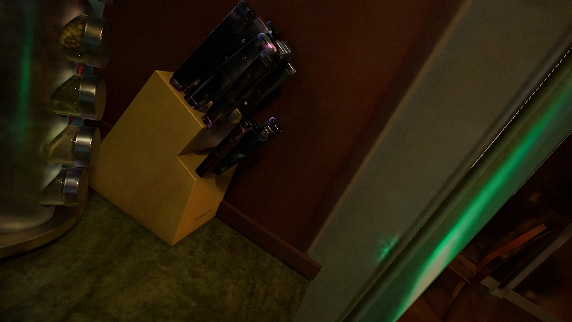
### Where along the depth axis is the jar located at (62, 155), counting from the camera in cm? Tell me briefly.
About 28.8 cm.

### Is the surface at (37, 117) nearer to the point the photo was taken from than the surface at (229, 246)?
yes

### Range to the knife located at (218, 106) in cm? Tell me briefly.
It's 32.2 cm away.

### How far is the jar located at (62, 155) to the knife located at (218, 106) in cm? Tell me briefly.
About 16.1 cm apart.

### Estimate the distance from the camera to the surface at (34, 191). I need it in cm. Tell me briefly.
Somewhere near 29.4 cm.

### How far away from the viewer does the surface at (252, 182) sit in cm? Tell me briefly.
Its depth is about 46.6 cm.

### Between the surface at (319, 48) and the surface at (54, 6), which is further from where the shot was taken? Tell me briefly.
The surface at (319, 48) is further.

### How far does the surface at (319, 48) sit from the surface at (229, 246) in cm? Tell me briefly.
~31.7 cm

